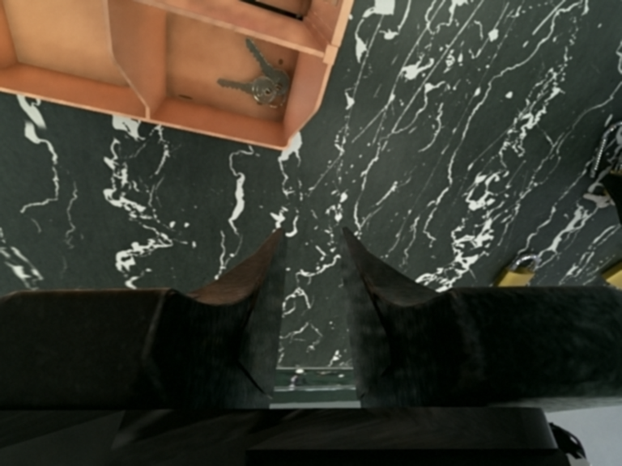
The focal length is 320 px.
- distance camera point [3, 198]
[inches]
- I'd say 9.6 in.
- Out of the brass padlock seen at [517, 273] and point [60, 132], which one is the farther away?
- The brass padlock seen at [517, 273] is more distant.
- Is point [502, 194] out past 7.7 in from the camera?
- Yep.
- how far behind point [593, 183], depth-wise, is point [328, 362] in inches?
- About 6.7 in further away.
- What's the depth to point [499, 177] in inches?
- Roughly 11.4 in.
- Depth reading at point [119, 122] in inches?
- Somewhere near 8.6 in.
